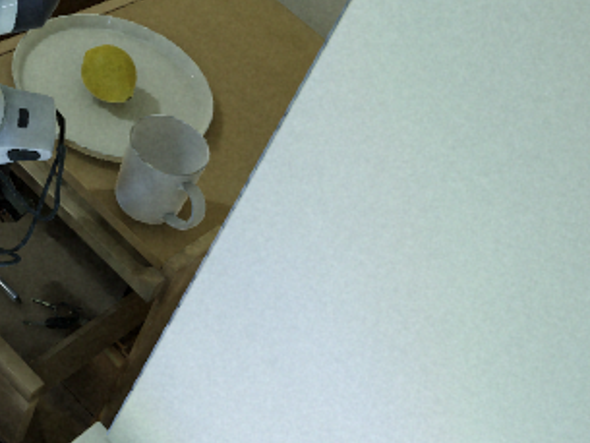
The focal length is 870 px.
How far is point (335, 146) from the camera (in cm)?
47.0
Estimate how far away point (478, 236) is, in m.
0.437
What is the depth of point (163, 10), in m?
1.278
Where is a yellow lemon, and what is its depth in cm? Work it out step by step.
Position in the image: (118, 72)
Edges: (109, 44), (109, 102)
Size in pixels = 102 - 44 = 58 px
Actual size: about 7.0 cm
Distance from the camera = focal length * actual size / size in pixels = 870 * 7.0 / 58 = 105.0 cm
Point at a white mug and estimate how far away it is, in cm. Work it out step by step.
Position in the image: (169, 149)
Edges: (155, 224), (175, 118)
Size in pixels = sqrt((175 - 155)^2 + (224 - 118)^2) = 108 px
Actual size: about 12.3 cm
Distance from the camera = focal length * actual size / size in pixels = 870 * 12.3 / 108 = 99.1 cm
